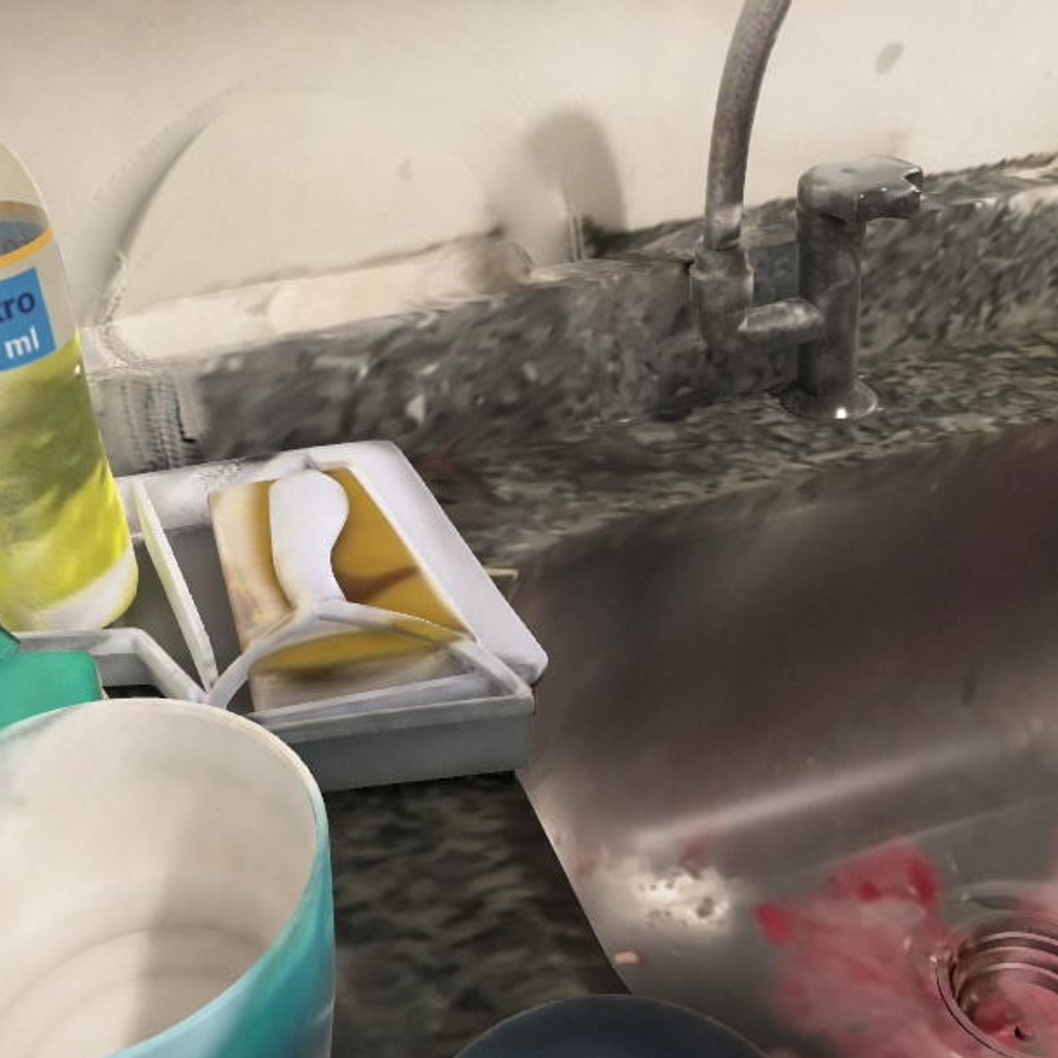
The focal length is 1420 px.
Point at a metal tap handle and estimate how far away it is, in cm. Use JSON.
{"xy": [865, 184], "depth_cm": 60.9}
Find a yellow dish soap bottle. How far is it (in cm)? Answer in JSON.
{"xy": [2, 320], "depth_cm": 48.3}
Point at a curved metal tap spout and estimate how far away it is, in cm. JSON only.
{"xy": [739, 80], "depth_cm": 56.4}
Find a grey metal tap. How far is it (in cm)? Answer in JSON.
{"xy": [816, 315], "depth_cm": 64.9}
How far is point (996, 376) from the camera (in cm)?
69.3
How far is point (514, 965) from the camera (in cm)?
42.4
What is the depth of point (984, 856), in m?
0.688
